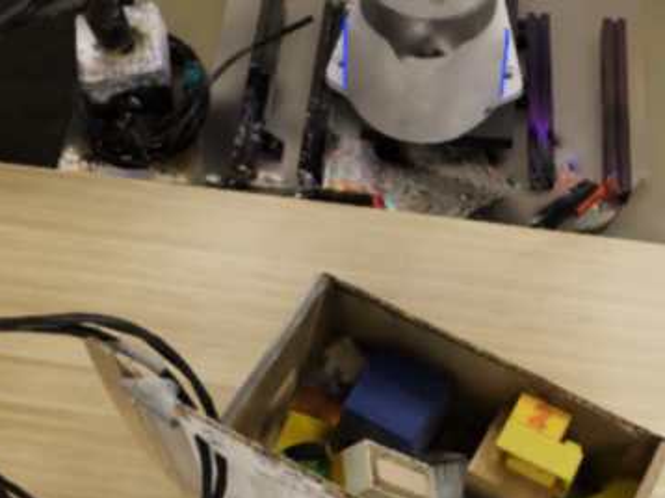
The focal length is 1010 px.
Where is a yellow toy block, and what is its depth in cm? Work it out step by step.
Position in the image: (539, 459)
Edge pixels: (505, 425), (580, 462)
Span in the image = √((580 − 505)² + (462 − 425)²) = 84 px
Real span ≈ 4.8 cm
Distance from the camera = focal length × real span / span in the image = 1010 × 4.8 / 84 = 57.7 cm
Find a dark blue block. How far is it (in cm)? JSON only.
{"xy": [392, 419], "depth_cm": 63.0}
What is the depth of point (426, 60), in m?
0.860
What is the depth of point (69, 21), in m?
2.145
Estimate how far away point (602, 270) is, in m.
0.750
